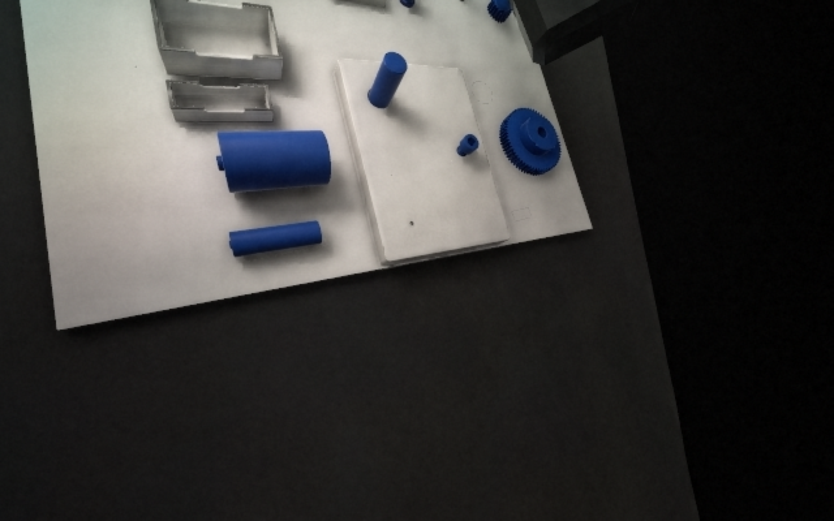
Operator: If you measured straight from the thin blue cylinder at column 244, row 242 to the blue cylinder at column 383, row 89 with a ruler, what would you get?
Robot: 13.4 centimeters
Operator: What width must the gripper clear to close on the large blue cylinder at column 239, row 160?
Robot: 3.2 centimeters
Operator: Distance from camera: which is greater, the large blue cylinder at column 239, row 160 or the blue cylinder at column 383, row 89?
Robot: The blue cylinder
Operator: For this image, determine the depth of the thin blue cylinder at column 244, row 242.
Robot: 19.3 centimeters
